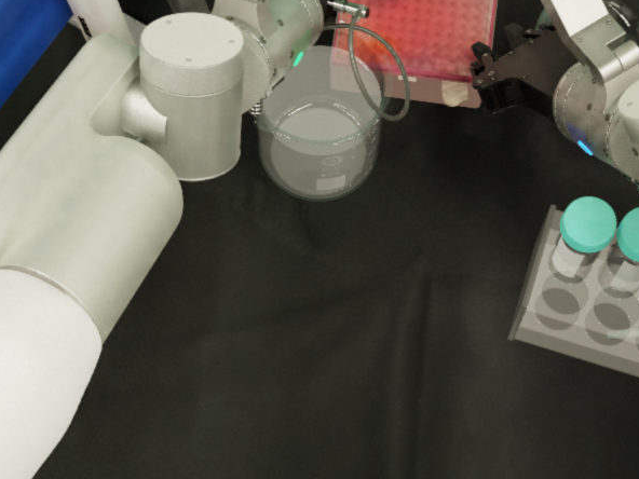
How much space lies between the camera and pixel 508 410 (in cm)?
108.6

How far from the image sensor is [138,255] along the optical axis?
82.2 cm

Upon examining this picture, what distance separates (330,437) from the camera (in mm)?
1077

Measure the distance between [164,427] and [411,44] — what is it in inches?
12.50

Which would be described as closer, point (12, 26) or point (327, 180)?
point (12, 26)

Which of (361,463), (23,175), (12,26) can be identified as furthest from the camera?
(361,463)

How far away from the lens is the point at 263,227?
1.130 metres

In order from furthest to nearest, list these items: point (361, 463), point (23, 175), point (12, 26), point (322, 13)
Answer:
point (361, 463) → point (322, 13) → point (12, 26) → point (23, 175)

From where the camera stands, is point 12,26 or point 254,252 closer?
point 12,26

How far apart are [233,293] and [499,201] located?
20.0cm

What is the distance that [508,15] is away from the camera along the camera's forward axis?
1193 millimetres

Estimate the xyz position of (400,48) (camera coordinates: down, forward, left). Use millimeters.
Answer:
(-135, 1127, -57)

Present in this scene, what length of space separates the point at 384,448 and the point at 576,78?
281mm

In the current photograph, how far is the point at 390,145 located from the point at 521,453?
9.43 inches

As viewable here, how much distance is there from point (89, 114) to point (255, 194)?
0.285 meters

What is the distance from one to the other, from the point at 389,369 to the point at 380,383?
0.012 metres

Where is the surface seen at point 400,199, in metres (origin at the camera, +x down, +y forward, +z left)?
(-0.029, 1.139, -0.058)

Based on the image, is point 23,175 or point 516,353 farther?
point 516,353

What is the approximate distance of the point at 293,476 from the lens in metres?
1.067

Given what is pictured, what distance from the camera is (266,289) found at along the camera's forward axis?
1.113 metres

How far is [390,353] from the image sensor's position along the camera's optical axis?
1099mm

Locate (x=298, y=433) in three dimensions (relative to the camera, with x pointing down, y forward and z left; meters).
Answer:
(0.130, 1.078, 0.014)

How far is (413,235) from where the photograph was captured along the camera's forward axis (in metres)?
1.129
